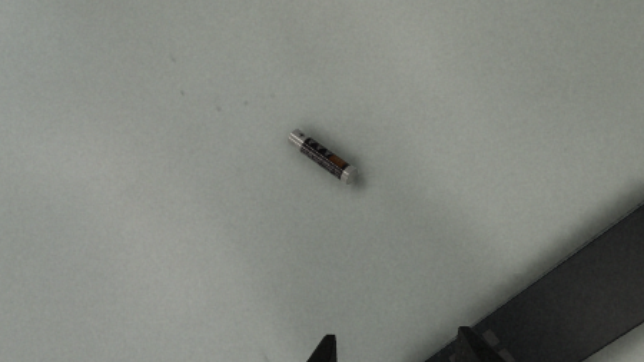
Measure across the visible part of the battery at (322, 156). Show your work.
True span ~ 4.4 cm
Edges: (290, 134), (354, 178)
Span in the image = sqrt((354 - 290)**2 + (178 - 134)**2) = 78 px
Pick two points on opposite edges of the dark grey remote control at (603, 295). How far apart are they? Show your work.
True span ~ 3.9 cm
Edges: (573, 252), (629, 331)
Span in the image = sqrt((629 - 573)**2 + (331 - 252)**2) = 97 px
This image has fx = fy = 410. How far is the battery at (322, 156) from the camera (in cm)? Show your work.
Distance from the camera = focal length * true span / span in the image = 410 * 4.4 / 78 = 23.1 cm
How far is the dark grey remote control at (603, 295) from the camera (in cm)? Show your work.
Distance from the camera = focal length * true span / span in the image = 410 * 3.9 / 97 = 16.5 cm
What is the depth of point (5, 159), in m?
0.328
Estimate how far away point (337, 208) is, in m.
0.229
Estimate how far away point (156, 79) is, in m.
0.273
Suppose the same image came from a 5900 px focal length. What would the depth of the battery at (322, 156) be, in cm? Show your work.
Distance from the camera = focal length * true span / span in the image = 5900 * 4.4 / 78 = 332.8 cm
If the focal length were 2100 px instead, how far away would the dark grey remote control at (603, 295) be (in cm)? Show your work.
Distance from the camera = focal length * true span / span in the image = 2100 * 3.9 / 97 = 84.4 cm
